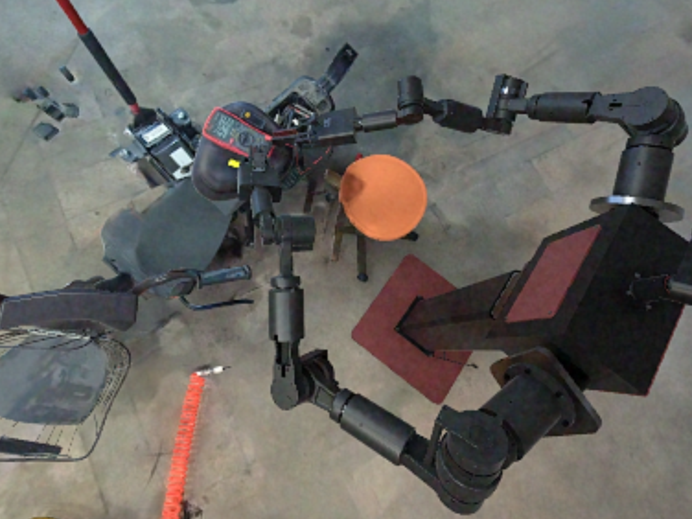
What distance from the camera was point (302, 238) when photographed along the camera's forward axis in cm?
78.3

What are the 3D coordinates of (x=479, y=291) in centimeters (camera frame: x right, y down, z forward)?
(38.7, 8.9, 121.4)

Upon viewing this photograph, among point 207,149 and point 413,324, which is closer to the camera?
point 207,149

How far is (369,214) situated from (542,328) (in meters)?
0.728

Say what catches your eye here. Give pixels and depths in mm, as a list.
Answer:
- scooter seat (221, 186): 1066 mm
- orange stool (378, 186): 1416 mm

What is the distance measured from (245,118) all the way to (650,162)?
3.123 feet

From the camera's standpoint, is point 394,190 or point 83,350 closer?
point 83,350

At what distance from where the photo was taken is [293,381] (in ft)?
2.574

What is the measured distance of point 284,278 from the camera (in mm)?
770

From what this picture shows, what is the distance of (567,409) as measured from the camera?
0.732m

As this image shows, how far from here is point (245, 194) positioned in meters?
0.878

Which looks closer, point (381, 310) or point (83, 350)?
point (83, 350)

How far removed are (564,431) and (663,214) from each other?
1.625 feet

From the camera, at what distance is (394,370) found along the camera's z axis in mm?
1729

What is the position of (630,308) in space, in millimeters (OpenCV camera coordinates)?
(500, 82, 750)

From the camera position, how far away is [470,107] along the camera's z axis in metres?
1.041

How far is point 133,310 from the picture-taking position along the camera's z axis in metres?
0.746

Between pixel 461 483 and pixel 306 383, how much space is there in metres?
0.319
